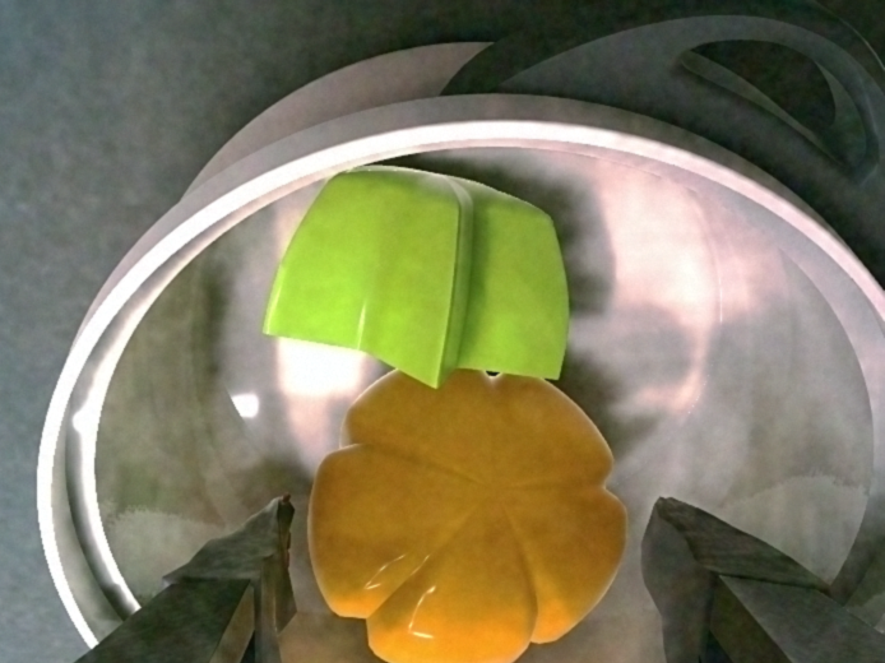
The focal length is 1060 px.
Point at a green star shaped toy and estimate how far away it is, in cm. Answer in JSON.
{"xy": [500, 293], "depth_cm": 15.4}
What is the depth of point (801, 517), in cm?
16.7
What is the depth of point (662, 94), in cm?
11.9
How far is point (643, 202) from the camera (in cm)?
17.5
